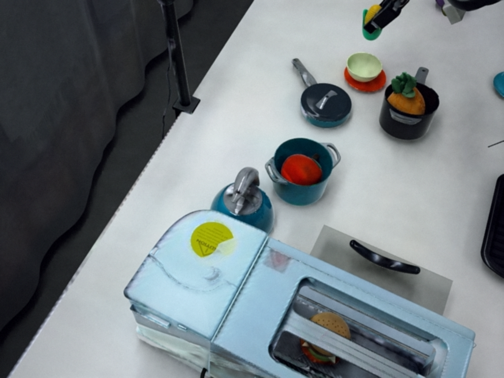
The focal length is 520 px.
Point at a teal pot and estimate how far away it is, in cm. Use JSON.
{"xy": [291, 148], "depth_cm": 105.1}
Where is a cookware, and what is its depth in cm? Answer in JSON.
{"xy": [327, 106], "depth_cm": 114.1}
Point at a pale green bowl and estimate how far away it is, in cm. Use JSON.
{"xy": [369, 70], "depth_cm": 123.8}
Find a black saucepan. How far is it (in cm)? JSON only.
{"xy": [399, 130], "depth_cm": 110.1}
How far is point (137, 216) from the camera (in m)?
1.014
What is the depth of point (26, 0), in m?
1.288
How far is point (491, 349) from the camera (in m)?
0.904
